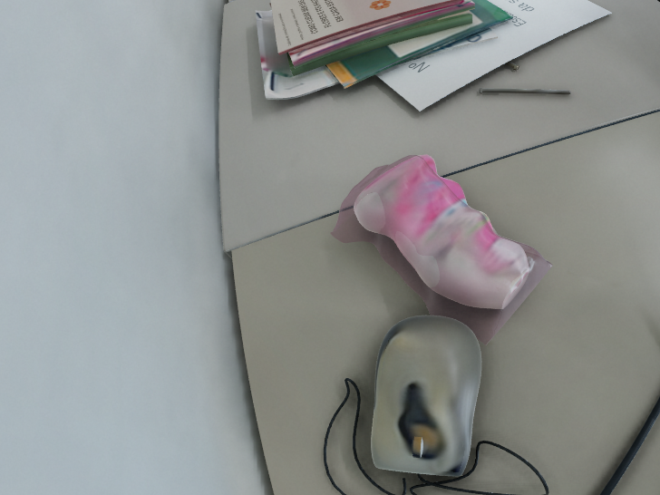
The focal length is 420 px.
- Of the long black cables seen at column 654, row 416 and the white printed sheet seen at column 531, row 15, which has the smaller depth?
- The long black cables.
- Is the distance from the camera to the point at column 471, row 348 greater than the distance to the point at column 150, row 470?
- Yes.
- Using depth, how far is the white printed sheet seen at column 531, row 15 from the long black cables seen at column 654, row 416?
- 42.4 cm.
